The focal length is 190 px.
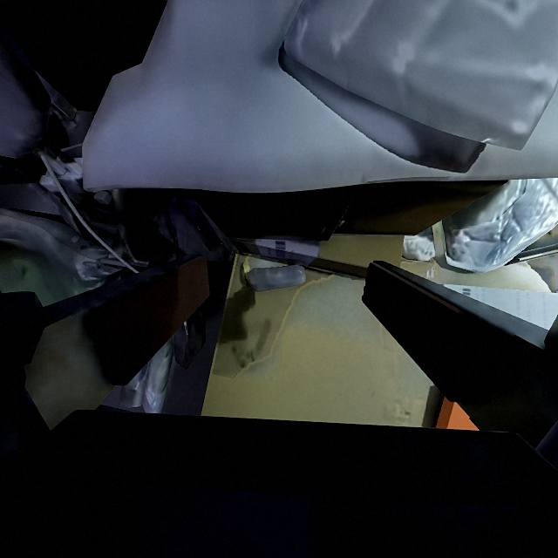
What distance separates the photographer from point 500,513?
13 mm

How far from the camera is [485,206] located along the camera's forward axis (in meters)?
0.17

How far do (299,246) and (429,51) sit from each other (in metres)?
0.13

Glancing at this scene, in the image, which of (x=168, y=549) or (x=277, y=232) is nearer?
(x=168, y=549)

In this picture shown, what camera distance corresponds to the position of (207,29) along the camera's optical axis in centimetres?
10.4

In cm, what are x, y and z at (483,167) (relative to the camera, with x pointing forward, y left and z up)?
(9.0, -9.9, 5.4)

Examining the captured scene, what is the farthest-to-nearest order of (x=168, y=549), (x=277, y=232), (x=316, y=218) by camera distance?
(x=277, y=232) → (x=316, y=218) → (x=168, y=549)

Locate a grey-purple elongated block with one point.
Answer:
[275, 277]

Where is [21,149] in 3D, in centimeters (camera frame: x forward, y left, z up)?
(26.8, 37.3, 18.8)

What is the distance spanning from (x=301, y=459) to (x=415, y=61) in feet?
0.46

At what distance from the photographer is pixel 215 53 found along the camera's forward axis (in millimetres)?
100

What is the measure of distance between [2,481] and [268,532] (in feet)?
0.06

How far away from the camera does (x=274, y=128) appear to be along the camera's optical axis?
9.0cm

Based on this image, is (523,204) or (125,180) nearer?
(125,180)

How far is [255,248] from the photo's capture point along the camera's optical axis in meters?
0.20

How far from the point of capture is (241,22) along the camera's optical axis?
103mm

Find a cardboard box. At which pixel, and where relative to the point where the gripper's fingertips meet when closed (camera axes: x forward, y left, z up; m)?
(369, 248), offset (0.075, -0.083, 0.025)

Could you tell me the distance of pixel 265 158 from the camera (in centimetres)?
8.7

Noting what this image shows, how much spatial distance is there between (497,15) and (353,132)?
0.07 m
